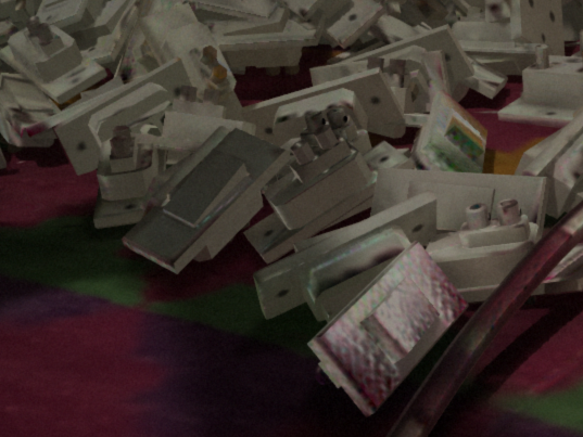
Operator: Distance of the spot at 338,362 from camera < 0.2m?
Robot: nope
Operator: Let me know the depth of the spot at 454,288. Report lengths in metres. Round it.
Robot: 0.36
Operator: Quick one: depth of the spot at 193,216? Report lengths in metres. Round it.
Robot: 0.41
